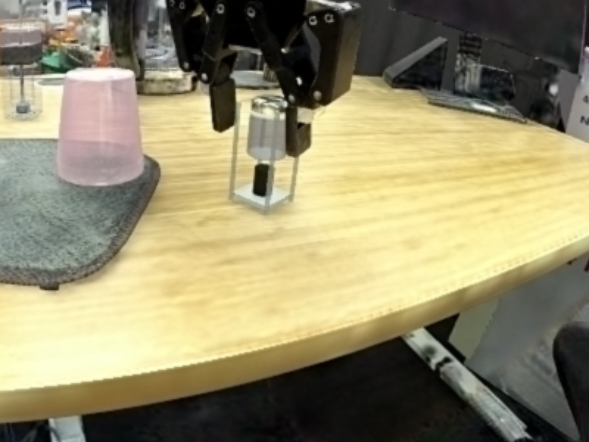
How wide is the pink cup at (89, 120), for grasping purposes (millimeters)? 64 millimeters
